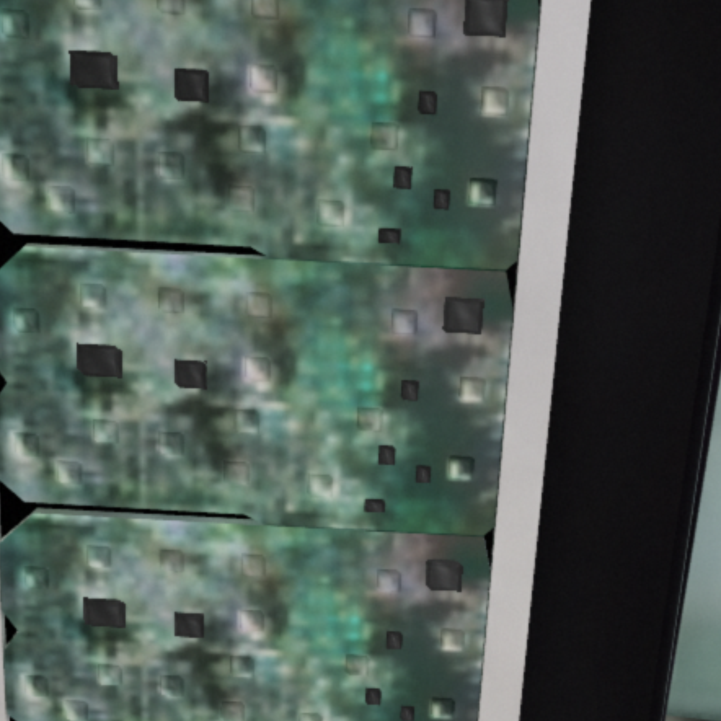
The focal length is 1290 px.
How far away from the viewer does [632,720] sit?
0.166 meters

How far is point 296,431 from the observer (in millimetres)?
136

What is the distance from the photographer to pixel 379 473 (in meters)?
0.138

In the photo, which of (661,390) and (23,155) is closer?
(23,155)

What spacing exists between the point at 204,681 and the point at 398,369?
0.144 ft

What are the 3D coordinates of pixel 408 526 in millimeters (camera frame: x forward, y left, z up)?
(140, -5, -18)

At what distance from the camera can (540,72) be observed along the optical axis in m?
0.123

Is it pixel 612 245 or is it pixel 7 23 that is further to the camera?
pixel 612 245

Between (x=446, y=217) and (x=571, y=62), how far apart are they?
1.9 centimetres

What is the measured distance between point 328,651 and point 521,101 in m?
0.065

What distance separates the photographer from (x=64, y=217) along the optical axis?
129mm

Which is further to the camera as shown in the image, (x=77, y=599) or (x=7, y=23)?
(x=77, y=599)

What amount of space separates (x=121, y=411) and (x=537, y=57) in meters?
0.056

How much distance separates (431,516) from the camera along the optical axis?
0.139 m

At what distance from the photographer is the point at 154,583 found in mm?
143

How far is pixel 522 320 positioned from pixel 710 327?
0.095 ft

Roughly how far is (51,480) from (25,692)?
27 mm

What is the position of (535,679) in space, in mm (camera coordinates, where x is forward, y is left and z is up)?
(164, -22, -41)

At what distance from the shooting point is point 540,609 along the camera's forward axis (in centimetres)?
16.1

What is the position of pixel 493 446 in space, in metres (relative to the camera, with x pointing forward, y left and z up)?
(0.136, -0.014, -0.009)

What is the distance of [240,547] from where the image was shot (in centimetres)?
14.1
